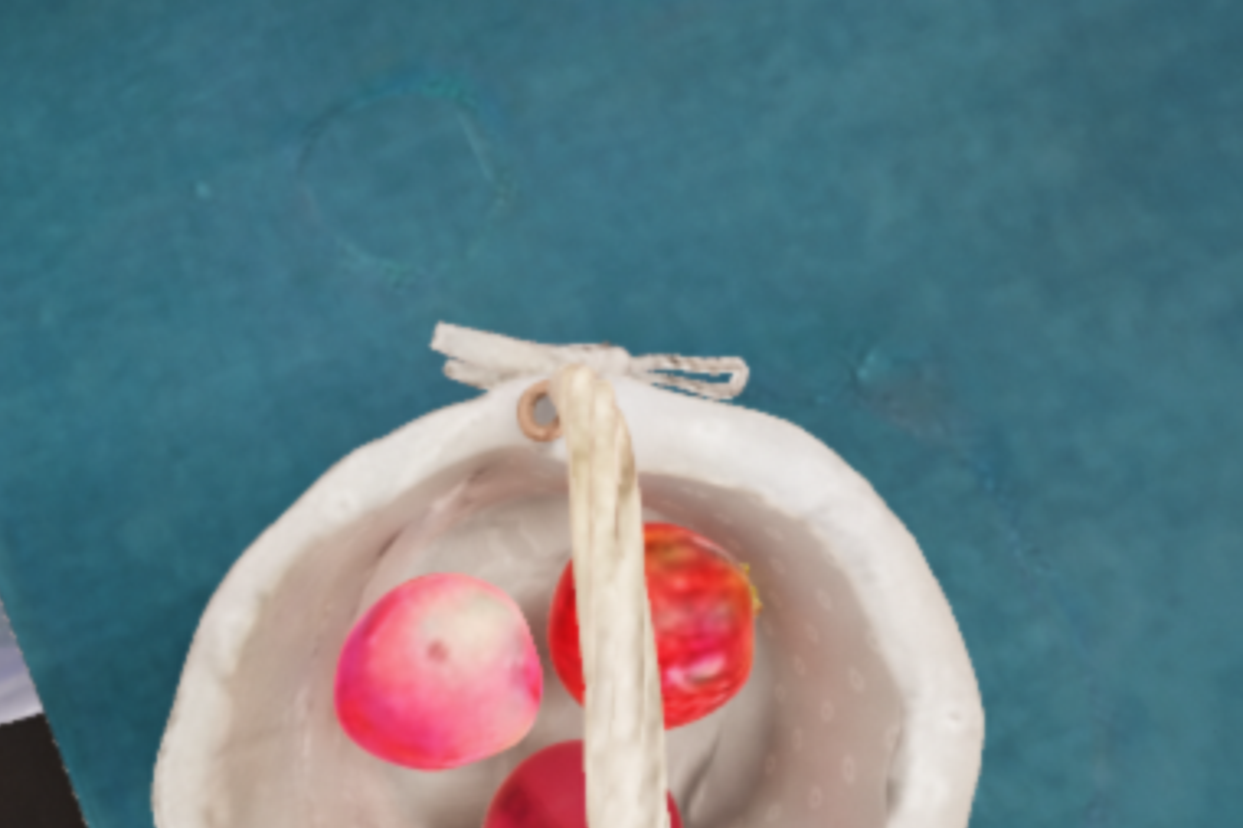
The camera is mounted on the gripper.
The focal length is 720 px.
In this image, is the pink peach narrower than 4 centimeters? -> nope
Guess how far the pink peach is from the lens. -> 24.3 centimeters
